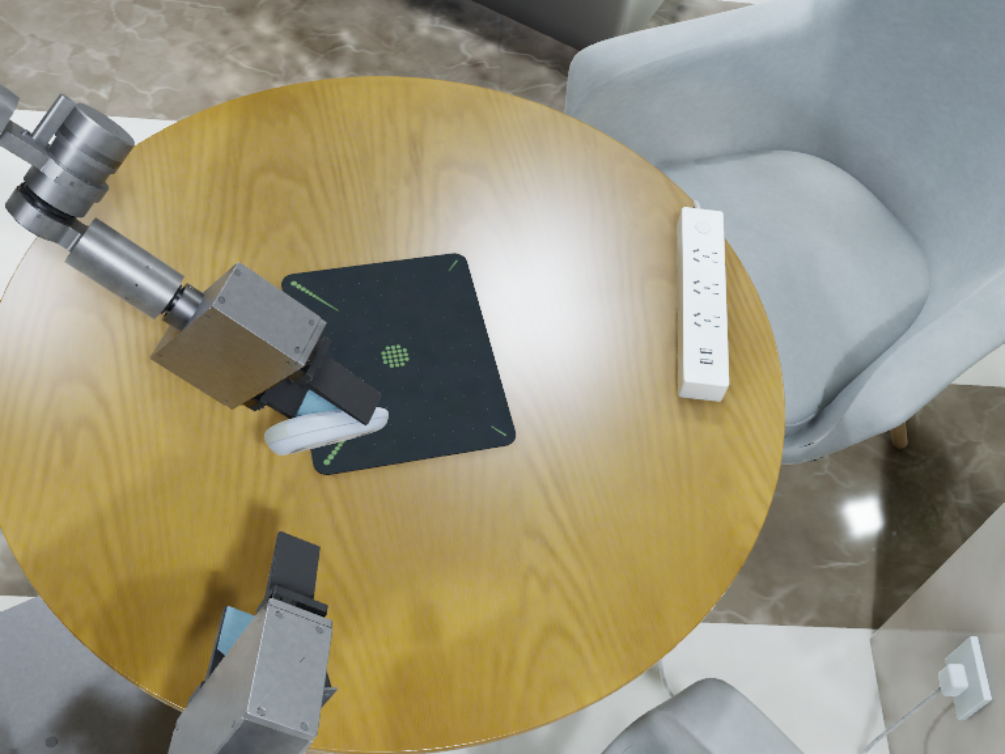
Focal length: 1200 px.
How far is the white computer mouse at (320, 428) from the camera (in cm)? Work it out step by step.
Actual span: about 10.3 cm
Endpoints: (266, 442), (387, 412)
Apparent span = sqrt((387 - 266)^2 + (442 - 412)^2) = 125 px
Distance = focal length * actual span / apparent span = 1200 * 10.3 / 125 = 98.9 cm
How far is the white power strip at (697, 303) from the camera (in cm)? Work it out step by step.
Actual span: about 5.3 cm
Endpoints: (676, 304), (726, 303)
Apparent span = sqrt((726 - 676)^2 + (304 - 303)^2) = 50 px
Distance = focal length * actual span / apparent span = 1200 * 5.3 / 50 = 127.2 cm
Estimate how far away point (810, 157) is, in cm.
189.6
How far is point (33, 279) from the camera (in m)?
1.256
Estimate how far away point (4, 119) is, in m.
0.845
